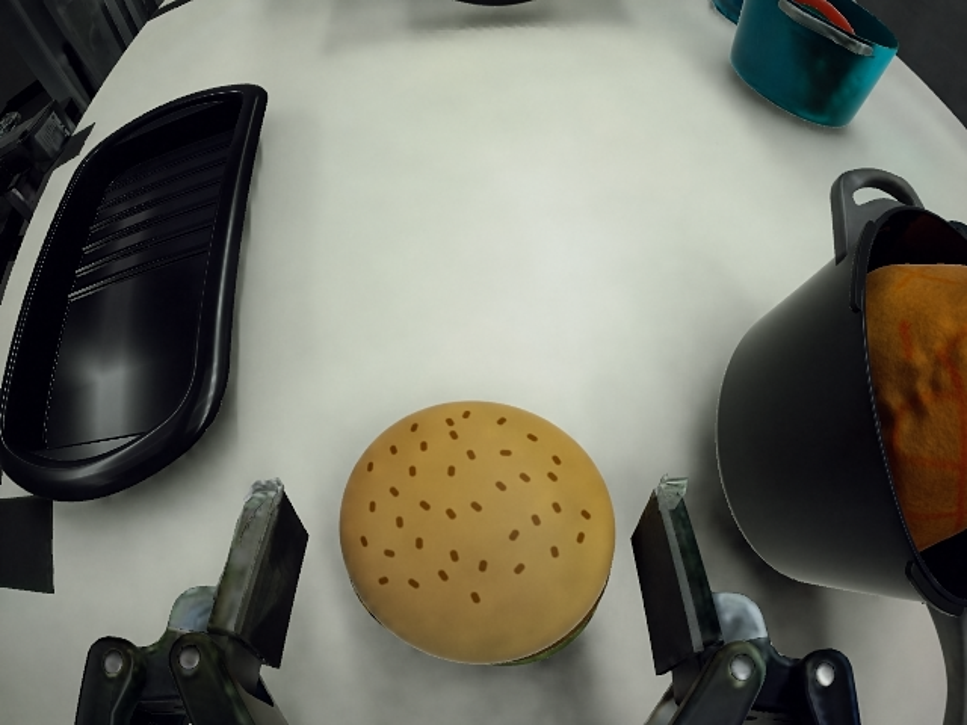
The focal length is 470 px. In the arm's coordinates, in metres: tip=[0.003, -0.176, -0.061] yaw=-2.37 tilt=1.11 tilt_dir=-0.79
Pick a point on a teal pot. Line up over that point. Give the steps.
Teal pot: at (784, 65)
Where the gripper would land: (469, 477)
Gap right in the picture ~ 0.198 m
Gap up in the picture ~ 0.239 m
Picture right, in the arm's axes = (cos(yaw), sin(yaw)) = (cos(-2.37), sin(-2.37)) = (-0.717, -0.697)
Picture up, in the arm's axes = (-sin(yaw), cos(yaw)) = (0.697, -0.717)
Move = gap right * picture right + gap up * picture up = 0.198 * (-0.717, -0.697) + 0.239 * (0.697, -0.717) = (0.025, -0.309) m
New position = tip + move = (0.003, -0.176) + (0.025, -0.309) = (0.028, -0.485) m
Length of the move = sqrt(0.025**2 + (-0.309)**2) = 0.310 m
Lined up before moving (within 0.02 m)? 0.310 >= 0.02, so no
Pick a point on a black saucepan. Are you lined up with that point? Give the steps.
Black saucepan: at (777, 401)
Where the gripper would land: (469, 477)
Gap right in the picture ~ 0.083 m
Gap up in the picture ~ 0.013 m
Picture right, in the arm's axes = (cos(yaw), sin(yaw)) = (cos(-2.37), sin(-2.37)) = (-0.717, -0.697)
Picture up, in the arm's axes = (-sin(yaw), cos(yaw)) = (0.697, -0.717)
Move = gap right * picture right + gap up * picture up = 0.083 * (-0.717, -0.697) + 0.013 * (0.697, -0.717) = (-0.050, -0.067) m
New position = tip + move = (0.003, -0.176) + (-0.050, -0.067) = (-0.047, -0.243) m
Length of the move = sqrt((-0.050)**2 + (-0.067)**2) = 0.084 m
Lined up (within 0.02 m)? 0.084 >= 0.02, so no
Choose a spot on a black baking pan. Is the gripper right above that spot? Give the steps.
Black baking pan: at (160, 195)
Where the gripper would land: (469, 477)
Gap right in the picture ~ -0.195 m
Gap up in the picture ~ 0.166 m
Picture right, in the arm's axes = (cos(yaw), sin(yaw)) = (cos(-2.37), sin(-2.37)) = (-0.717, -0.697)
Picture up, in the arm's axes = (-sin(yaw), cos(yaw)) = (0.697, -0.717)
Move = gap right * picture right + gap up * picture up = -0.195 * (-0.717, -0.697) + 0.166 * (0.697, -0.717) = (0.256, 0.017) m
New position = tip + move = (0.003, -0.176) + (0.256, 0.017) = (0.259, -0.159) m
Length of the move = sqrt(0.256**2 + 0.017**2) = 0.257 m
Lined up (within 0.02 m)? 0.257 >= 0.02, so no
